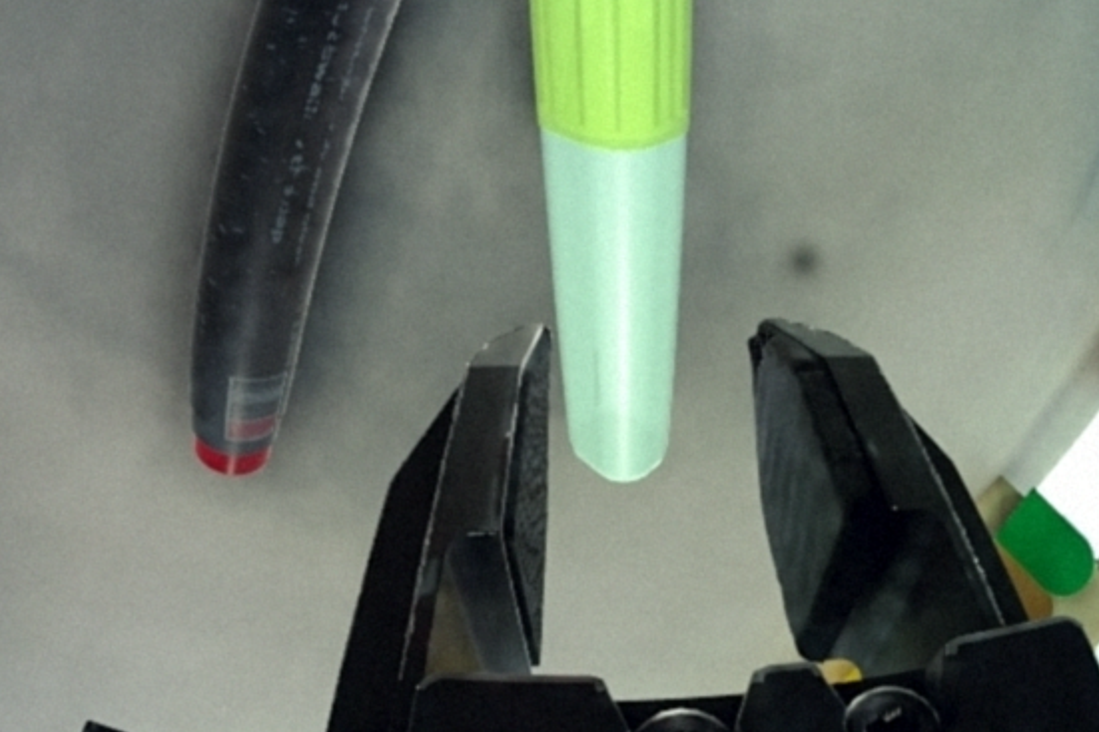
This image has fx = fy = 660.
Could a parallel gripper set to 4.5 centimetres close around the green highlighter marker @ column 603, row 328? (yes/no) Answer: yes
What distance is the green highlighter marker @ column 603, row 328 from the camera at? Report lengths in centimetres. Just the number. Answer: 11
